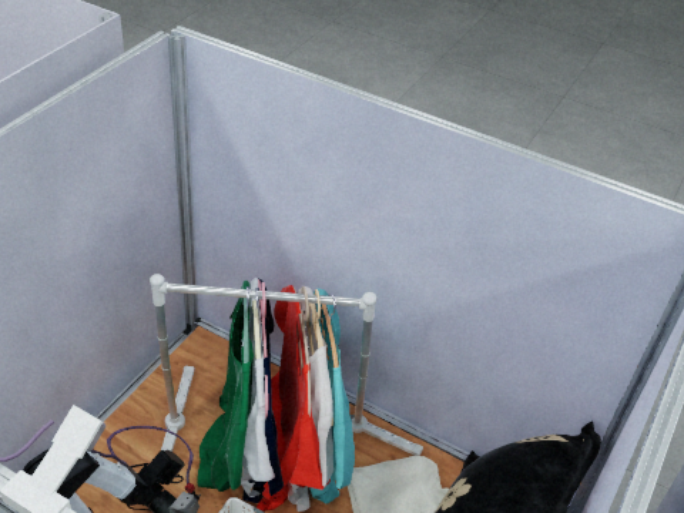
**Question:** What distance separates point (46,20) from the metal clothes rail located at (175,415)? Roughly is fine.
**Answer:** Close to 1.1 m.

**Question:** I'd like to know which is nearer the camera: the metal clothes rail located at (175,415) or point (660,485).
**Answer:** The nearer one is the metal clothes rail located at (175,415).

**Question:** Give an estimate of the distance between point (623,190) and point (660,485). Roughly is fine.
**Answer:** 1.9 m

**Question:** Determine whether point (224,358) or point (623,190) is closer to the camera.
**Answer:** Should be point (623,190).

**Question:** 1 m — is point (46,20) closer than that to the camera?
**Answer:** No.

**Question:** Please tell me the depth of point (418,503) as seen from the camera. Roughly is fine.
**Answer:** Looks like 2.1 m.

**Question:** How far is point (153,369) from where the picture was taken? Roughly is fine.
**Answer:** 2.5 m.

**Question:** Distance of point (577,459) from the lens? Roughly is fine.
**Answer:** Point (577,459) sits about 1.9 m away.

